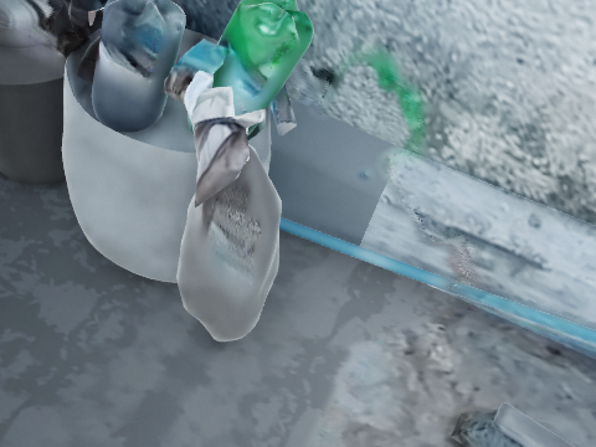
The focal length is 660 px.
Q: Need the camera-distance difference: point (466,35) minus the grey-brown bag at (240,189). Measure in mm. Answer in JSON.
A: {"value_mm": 177}
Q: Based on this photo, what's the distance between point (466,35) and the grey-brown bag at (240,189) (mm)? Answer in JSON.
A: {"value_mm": 376}
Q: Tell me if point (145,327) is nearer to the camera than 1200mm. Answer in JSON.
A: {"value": true}
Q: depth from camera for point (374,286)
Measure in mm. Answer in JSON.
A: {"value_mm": 1014}
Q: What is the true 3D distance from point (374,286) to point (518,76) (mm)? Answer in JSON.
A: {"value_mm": 370}
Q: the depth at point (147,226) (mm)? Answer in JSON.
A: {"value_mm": 843}
